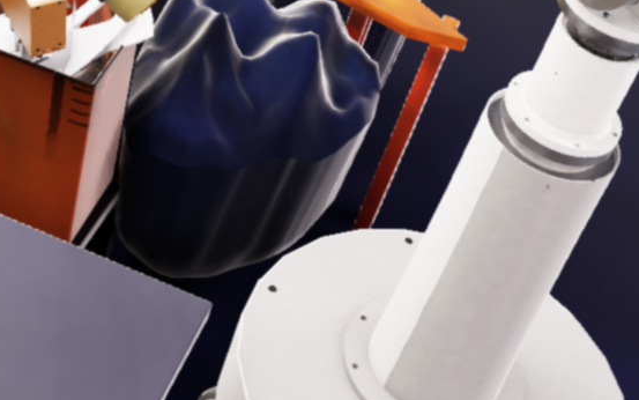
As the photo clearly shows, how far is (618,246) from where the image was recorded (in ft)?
8.273

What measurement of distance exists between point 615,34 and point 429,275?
40.1 centimetres

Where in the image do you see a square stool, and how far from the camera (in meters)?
(35, 385), 1.368 meters

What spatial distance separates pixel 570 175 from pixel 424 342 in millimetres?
300

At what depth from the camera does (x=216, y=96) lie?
1.821 meters

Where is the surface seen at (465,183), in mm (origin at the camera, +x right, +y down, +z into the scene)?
(164, -19, 1433)

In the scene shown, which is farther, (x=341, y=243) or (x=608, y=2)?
(x=341, y=243)

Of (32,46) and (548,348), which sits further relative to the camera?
(548,348)

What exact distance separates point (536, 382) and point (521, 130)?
49.1 cm

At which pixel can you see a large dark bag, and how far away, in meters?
[202,180], 1.819 meters

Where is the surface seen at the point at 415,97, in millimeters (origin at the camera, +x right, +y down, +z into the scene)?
(158, -168, 2089)

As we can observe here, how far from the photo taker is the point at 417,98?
2.088m

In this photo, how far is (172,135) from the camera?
1770 mm

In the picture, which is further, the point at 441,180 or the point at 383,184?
the point at 441,180

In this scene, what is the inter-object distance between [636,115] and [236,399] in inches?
62.71

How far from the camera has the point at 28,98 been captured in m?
1.603

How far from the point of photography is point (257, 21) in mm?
1963

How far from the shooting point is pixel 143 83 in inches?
73.15

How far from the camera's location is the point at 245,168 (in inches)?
71.90
